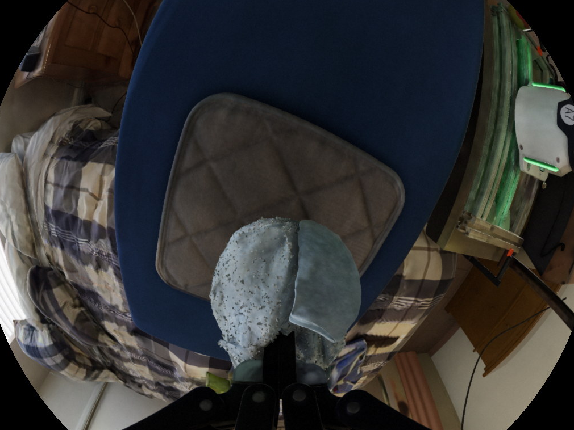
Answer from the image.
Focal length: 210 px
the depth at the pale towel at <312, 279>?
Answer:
The depth is 8.2 cm.
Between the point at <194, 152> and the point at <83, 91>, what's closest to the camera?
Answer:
The nearer one is the point at <194, 152>.
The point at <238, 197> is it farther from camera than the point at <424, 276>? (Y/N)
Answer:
N
